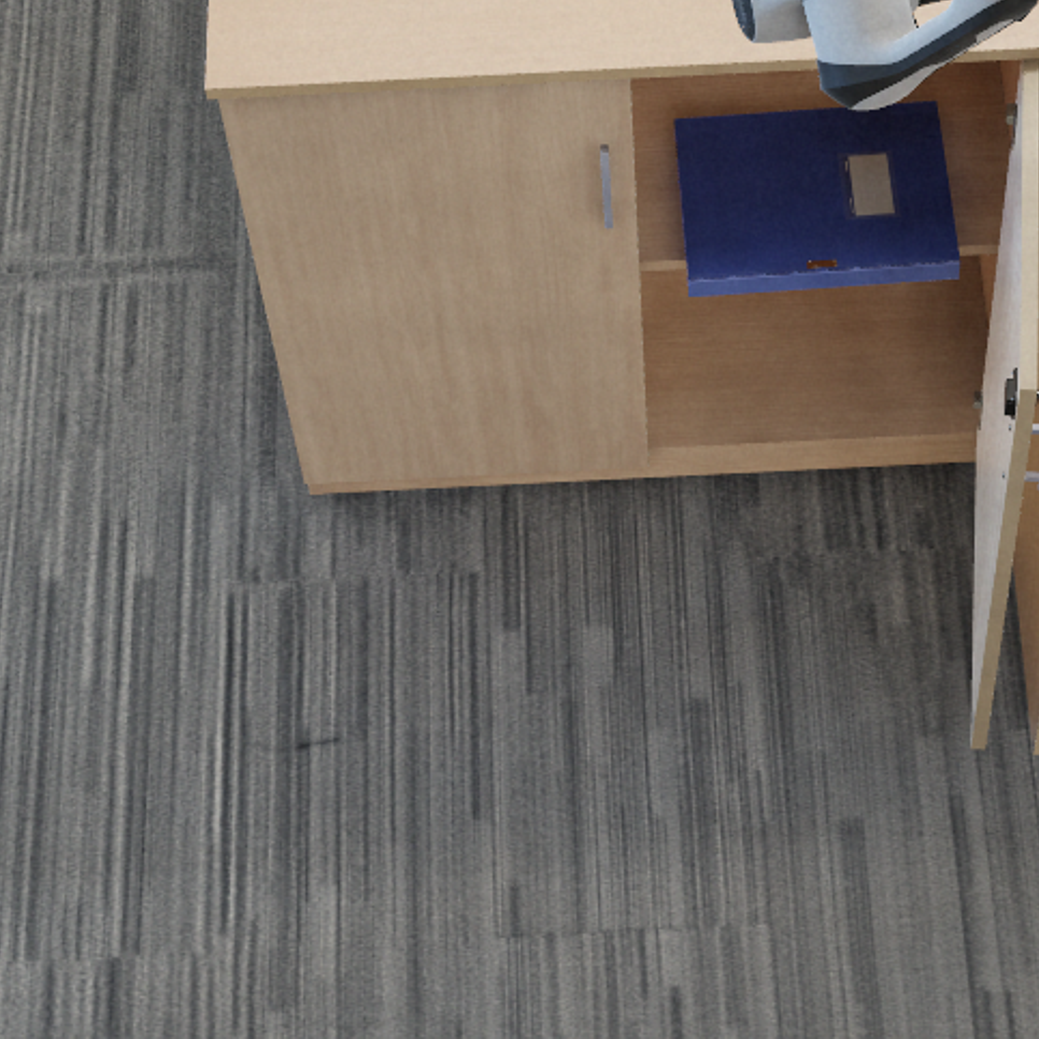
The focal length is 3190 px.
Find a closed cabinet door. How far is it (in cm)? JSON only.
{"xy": [433, 233], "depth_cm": 362.9}
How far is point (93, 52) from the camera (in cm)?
455.2
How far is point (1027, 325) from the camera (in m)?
3.212
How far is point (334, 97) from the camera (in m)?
3.412
